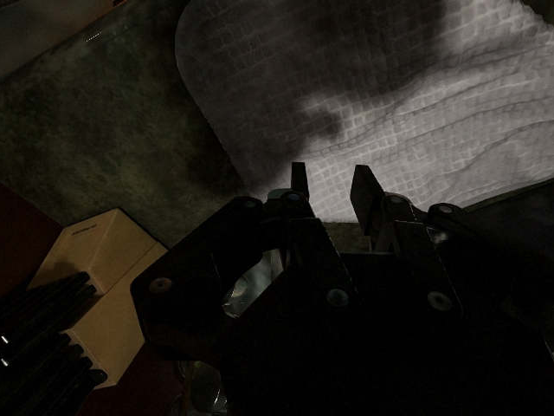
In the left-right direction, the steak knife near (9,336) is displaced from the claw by 27.6 cm left.
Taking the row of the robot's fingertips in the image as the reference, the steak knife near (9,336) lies below it.
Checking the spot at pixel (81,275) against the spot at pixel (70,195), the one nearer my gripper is the spot at pixel (81,275).
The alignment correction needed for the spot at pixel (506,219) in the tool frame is 32.9 cm right and 18.9 cm down.
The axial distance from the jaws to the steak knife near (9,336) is 2.7 cm.
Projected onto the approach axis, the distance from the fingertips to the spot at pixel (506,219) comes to 23.9 cm.
